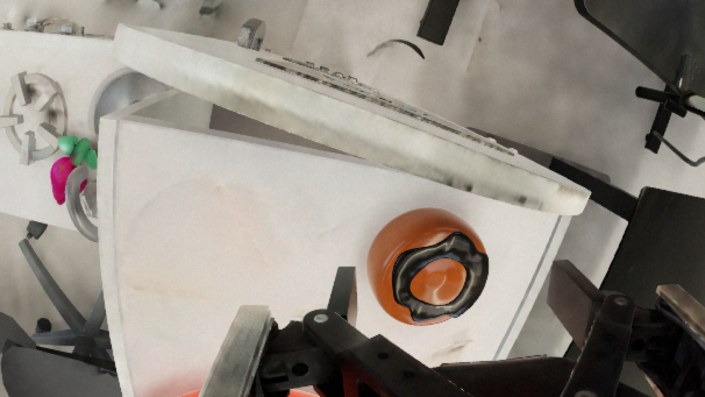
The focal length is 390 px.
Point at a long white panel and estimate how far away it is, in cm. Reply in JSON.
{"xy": [426, 139], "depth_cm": 12.4}
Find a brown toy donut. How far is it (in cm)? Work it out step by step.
Location: (403, 260)
Edges: (370, 287), (483, 245)
Span in the image = sqrt((483 - 370)^2 + (287 - 245)^2) = 121 px
Actual span ≈ 5.7 cm
Depth = focal length * actual span / span in the image = 390 * 5.7 / 121 = 18.4 cm
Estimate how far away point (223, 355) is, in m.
0.084
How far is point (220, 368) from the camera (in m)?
0.079
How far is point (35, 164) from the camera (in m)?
0.417
